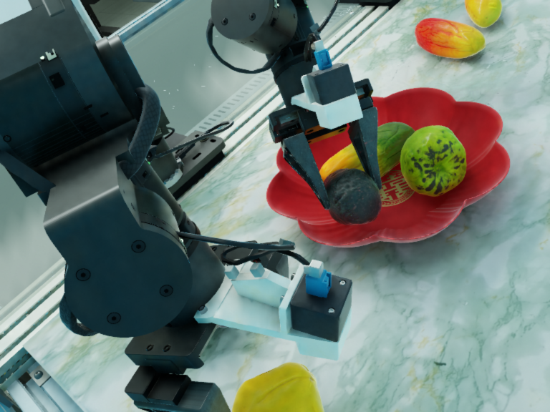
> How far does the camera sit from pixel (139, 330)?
260mm
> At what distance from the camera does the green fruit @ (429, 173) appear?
541mm
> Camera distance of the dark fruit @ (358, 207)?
498mm
